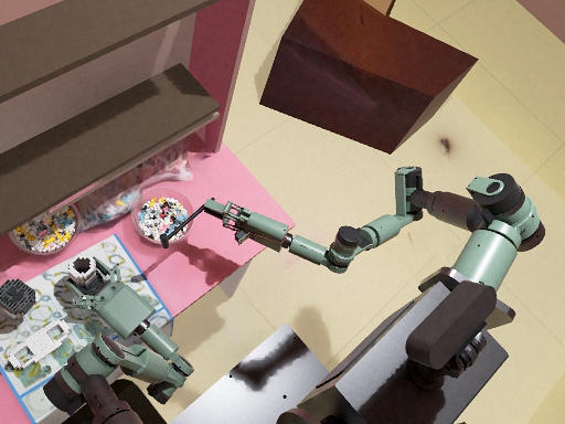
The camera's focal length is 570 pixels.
How far away does the black hammer at 177,230 sit from the point where this was shot?

136 cm

distance camera pixel 23,405

128 cm

Estimate the distance between the camera and pixel 35,247.

138 cm

Give the 3D distance separating pixel 345,384 and the black hammer at 177,230.

63 cm

Is pixel 326,394 at a shallower depth than pixel 413,184? Yes or no?

yes

is the camera less than 50 cm away from pixel 345,384
Yes or no?

no

When you look at this photo, can you tell me which of the two, pixel 341,251 or pixel 164,230, is positioned farther away from the camera that took it?

pixel 164,230

